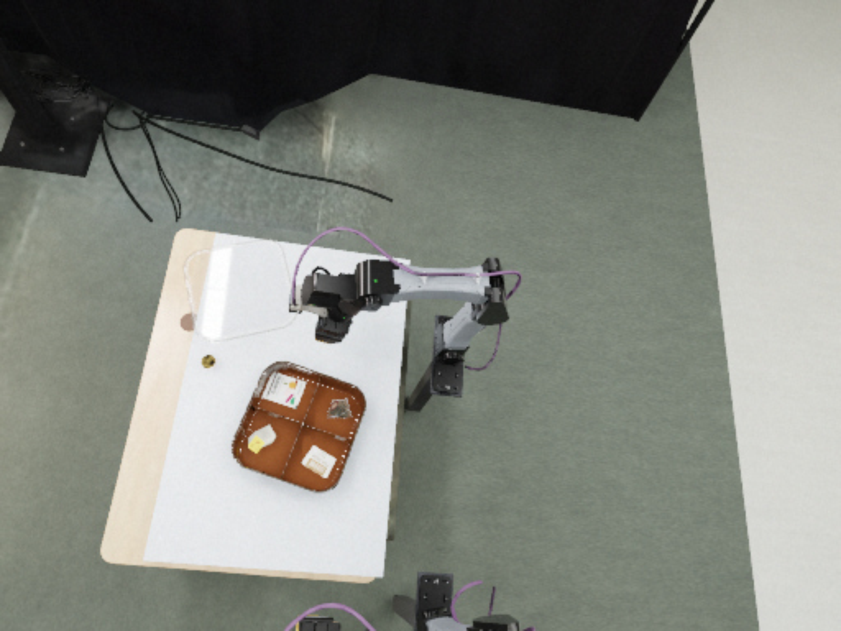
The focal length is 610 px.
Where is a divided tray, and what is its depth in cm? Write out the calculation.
Location: (307, 414)
Opposite edges: (279, 481), (318, 371)
Size in the image = sqrt((318 - 279)**2 + (481 - 371)**2) = 117 px
Physical size ~ 26.3 cm
Depth = focal length * physical size / size in the image = 610 * 26.3 / 117 = 137.1 cm
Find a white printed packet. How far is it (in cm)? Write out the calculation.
Location: (283, 391)
Opposite edges: (267, 384), (302, 396)
Size in the image = sqrt((302 - 267)**2 + (396 - 384)**2) = 37 px
Physical size ~ 8.6 cm
Depth = focal length * physical size / size in the image = 610 * 8.6 / 37 = 141.8 cm
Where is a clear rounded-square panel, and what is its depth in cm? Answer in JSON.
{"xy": [232, 285], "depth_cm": 152.8}
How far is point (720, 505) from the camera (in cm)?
214.8
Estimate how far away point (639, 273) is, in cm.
244.2
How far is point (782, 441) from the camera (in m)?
2.28
